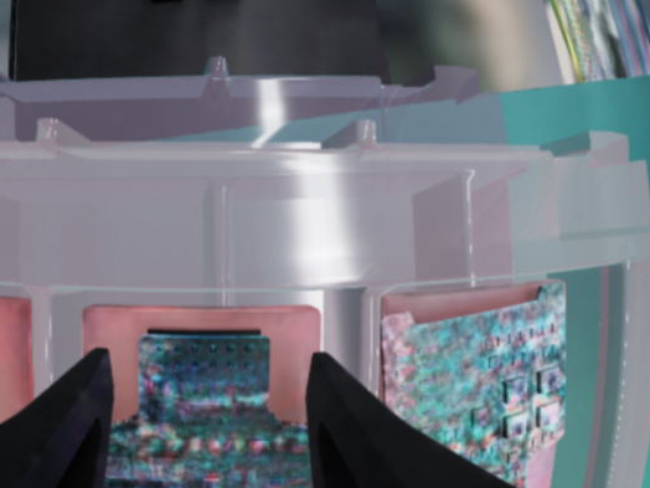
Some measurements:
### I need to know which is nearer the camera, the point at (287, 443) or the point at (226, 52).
point at (287, 443)

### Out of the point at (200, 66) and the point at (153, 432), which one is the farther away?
point at (200, 66)

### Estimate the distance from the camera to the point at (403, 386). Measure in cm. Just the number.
12.6

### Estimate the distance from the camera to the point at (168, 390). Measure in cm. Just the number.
11.4

